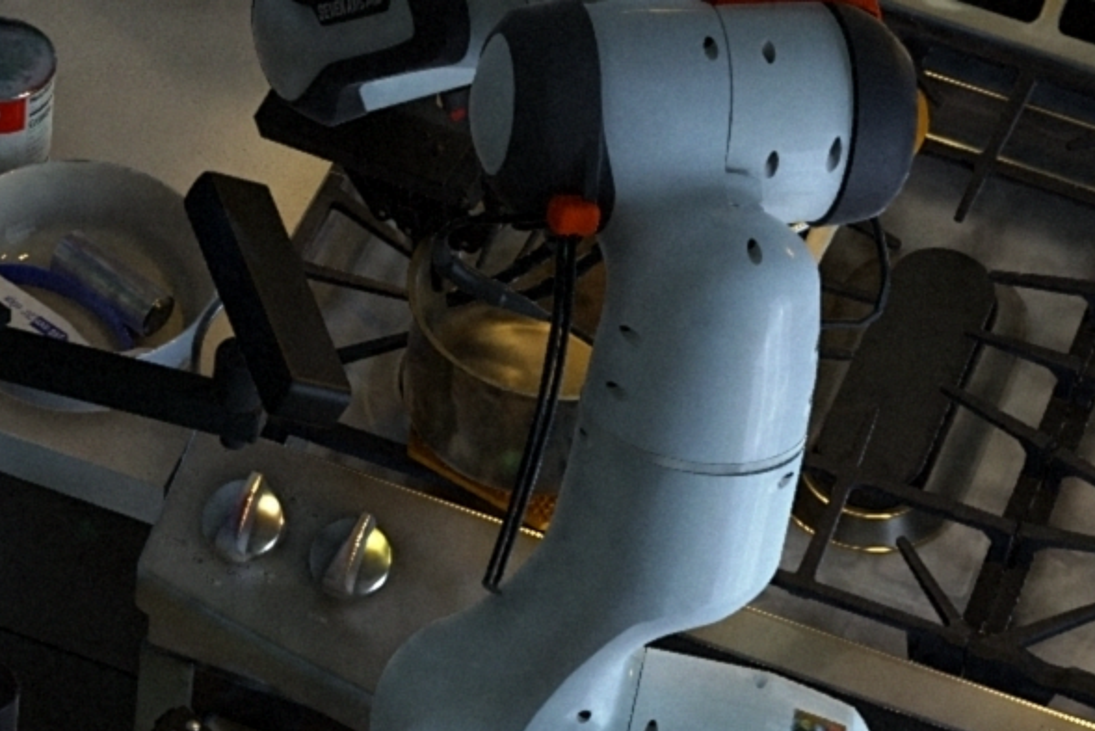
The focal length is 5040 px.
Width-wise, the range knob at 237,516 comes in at 0.05 m.
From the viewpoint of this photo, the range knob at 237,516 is 3.03 m away.
